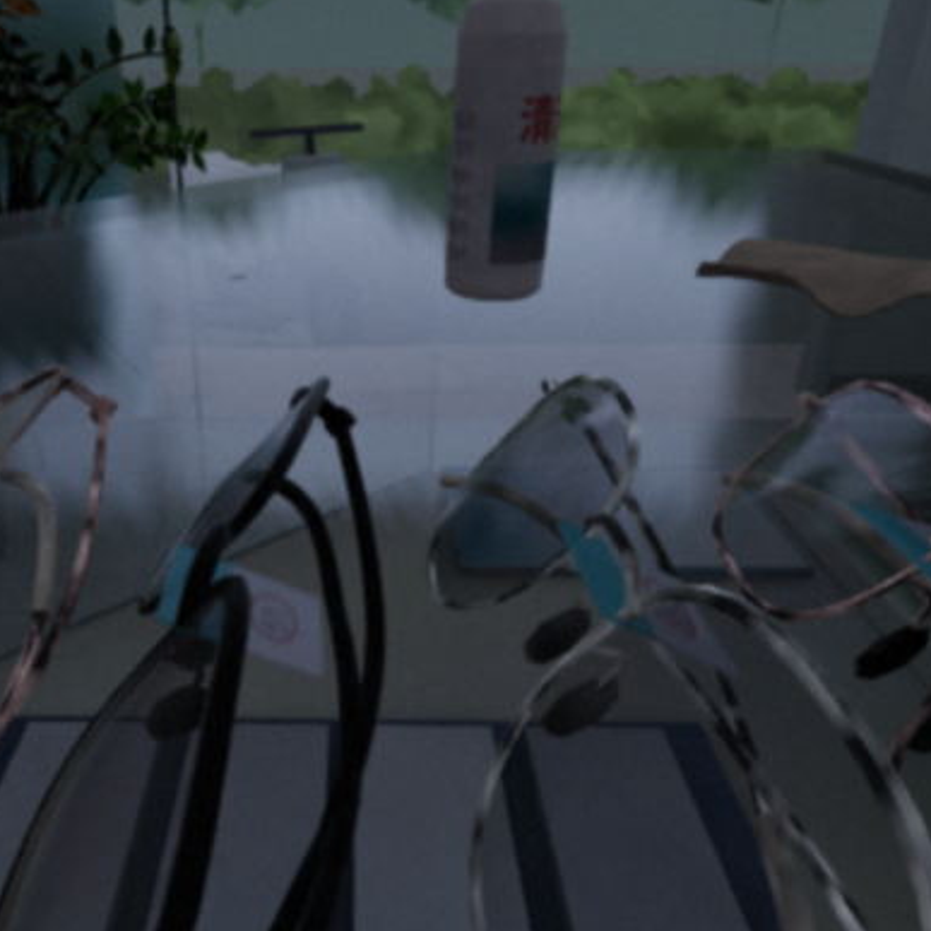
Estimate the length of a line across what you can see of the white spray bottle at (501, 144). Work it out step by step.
Real size ≈ 2.9 cm
Endpoints: (452, 141), (555, 148)
Size in pixels = √((555 - 452)² + (148 - 141)²) = 103 px
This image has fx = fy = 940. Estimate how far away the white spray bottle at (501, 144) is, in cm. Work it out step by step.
Depth = focal length · real size / size in pixels = 940 · 2.9 / 103 = 26.5 cm
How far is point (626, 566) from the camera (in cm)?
9.6
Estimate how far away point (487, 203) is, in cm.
26.6
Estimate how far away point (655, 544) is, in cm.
13.7
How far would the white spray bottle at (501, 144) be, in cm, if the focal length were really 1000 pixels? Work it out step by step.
Depth = focal length · real size / size in pixels = 1000 · 2.9 / 103 = 28.2 cm
